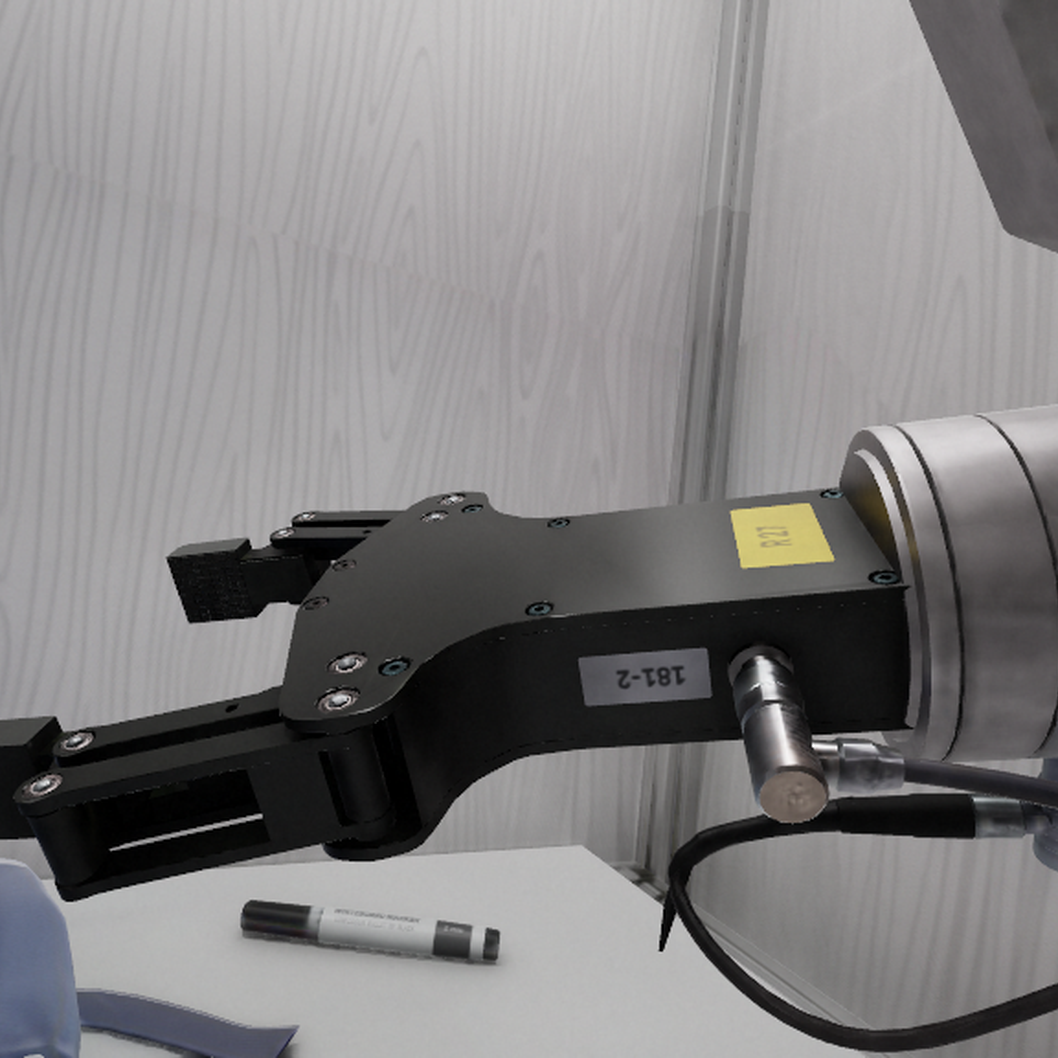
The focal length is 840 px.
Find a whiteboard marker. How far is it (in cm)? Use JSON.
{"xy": [353, 934], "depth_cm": 46.2}
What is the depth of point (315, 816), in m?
0.12
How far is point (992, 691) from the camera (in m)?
0.12
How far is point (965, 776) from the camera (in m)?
0.10
